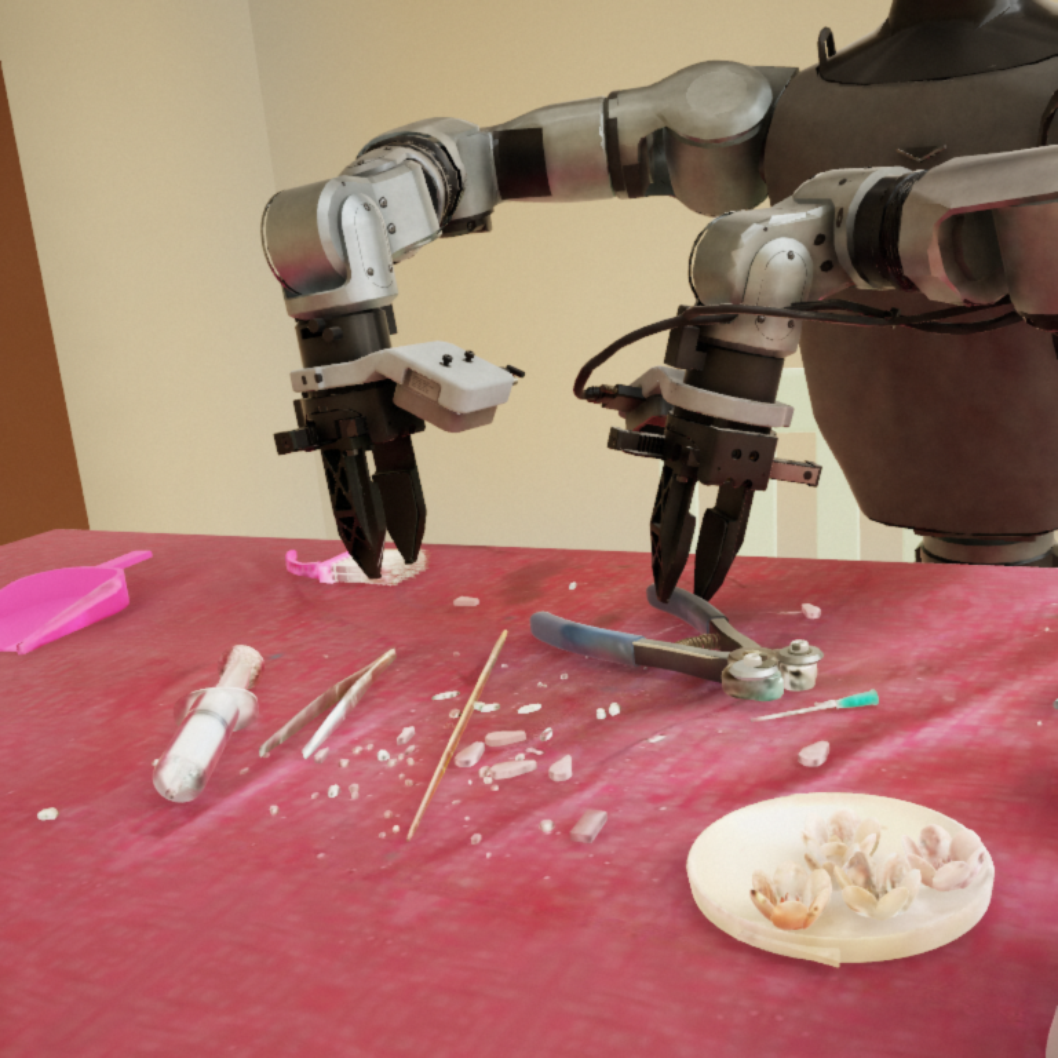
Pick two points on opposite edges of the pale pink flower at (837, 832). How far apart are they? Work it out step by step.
True size ≈ 2.7 cm
Opposite edges: (799, 832), (881, 832)
Size in pixels = 881 − 799 = 82 px
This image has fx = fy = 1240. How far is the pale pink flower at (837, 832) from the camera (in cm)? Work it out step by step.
Distance = focal length × true size ÷ size in pixels = 1240 × 2.7 ÷ 82 = 40.8 cm
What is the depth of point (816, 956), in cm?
35.5
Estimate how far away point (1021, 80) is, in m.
0.66
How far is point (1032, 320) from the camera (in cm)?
54.9
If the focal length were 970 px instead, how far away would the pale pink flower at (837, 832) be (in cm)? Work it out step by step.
Distance = focal length × true size ÷ size in pixels = 970 × 2.7 ÷ 82 = 31.9 cm
